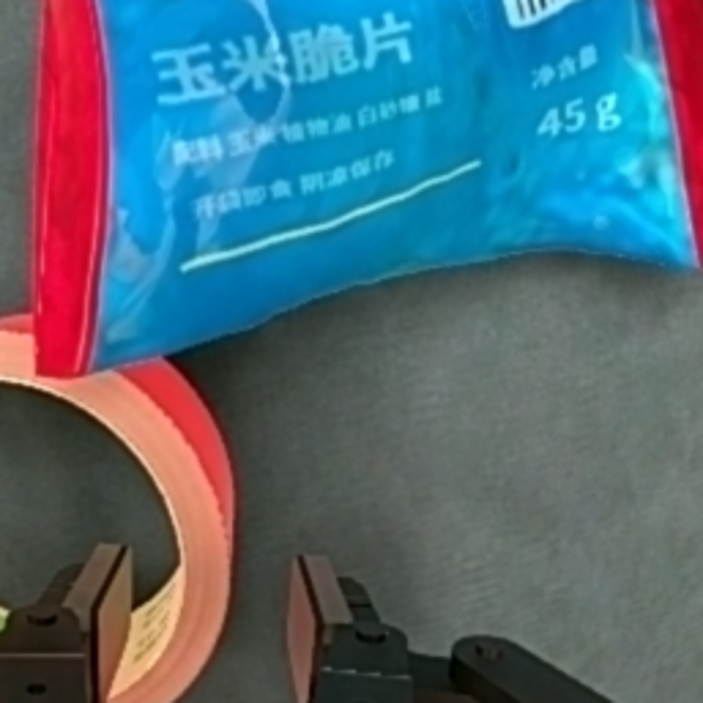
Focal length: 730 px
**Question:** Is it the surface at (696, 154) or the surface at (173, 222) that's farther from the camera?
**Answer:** surface at (696, 154)

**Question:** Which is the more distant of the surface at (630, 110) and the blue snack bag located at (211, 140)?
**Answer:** surface at (630, 110)

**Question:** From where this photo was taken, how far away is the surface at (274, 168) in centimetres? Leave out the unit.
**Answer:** 12.3

